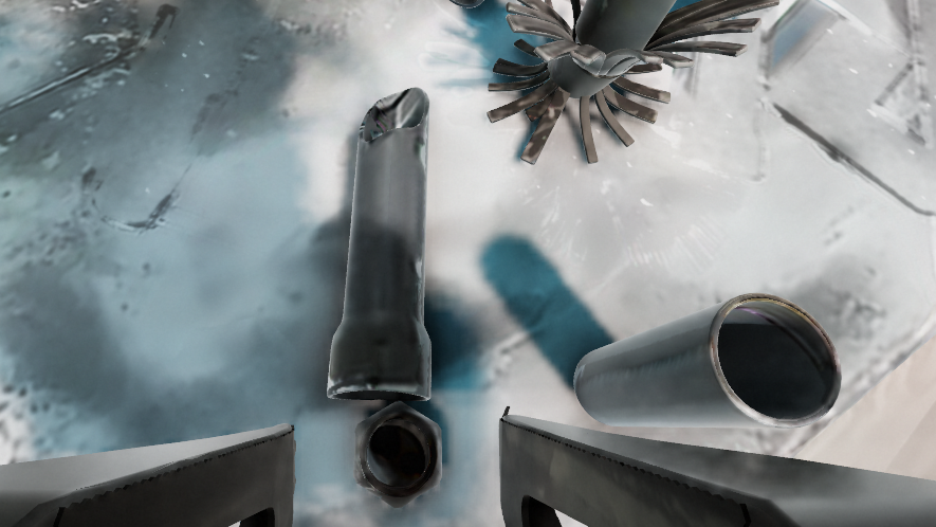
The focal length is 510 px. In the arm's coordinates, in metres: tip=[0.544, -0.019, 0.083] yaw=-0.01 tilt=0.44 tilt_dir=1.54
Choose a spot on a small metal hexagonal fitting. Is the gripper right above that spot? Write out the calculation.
Small metal hexagonal fitting: pixel (408, 440)
Spot straight below the gripper: (398, 443)
Gap right in the picture ≈ 0.003 m
Gap up in the picture ≈ 0.001 m
Picture right, in the arm's axes = (cos(yaw), sin(yaw)) = (cos(-0.01), sin(-0.01)) = (1.000, -0.010)
Picture up, in the arm's axes = (-sin(yaw), cos(yaw)) = (0.010, 1.000)
Move = gap right × picture right + gap up × picture up = 0.003 × (1.000, -0.010) + 0.001 × (0.010, 1.000) = (0.003, 0.001) m
Target = tip + move = (0.544, -0.019) + (0.003, 0.001) = (0.547, -0.018) m
Distance to move = √(0.003² + 0.001²) = 0.003 m
Lined up (within 0.02 m)? 0.003 < 0.02, so yes
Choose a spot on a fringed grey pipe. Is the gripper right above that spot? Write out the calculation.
Fringed grey pipe: pixel (631, 20)
Spot straight below the gripper: (398, 443)
Gap right in the picture ≈ 0.060 m
Gap up in the picture ≈ 0.102 m
Picture right, in the arm's axes = (cos(yaw), sin(yaw)) = (cos(-0.01), sin(-0.01)) = (1.000, -0.010)
Picture up, in the arm's axes = (-sin(yaw), cos(yaw)) = (0.010, 1.000)
Move = gap right × picture right + gap up × picture up = 0.060 × (1.000, -0.010) + 0.102 × (0.010, 1.000) = (0.061, 0.101) m
Target = tip + move = (0.544, -0.019) + (0.061, 0.101) = (0.605, 0.082) m
Distance to move = √(0.061² + 0.101²) = 0.118 m
Lined up (within 0.02 m)? 0.118 ≥ 0.02, so no
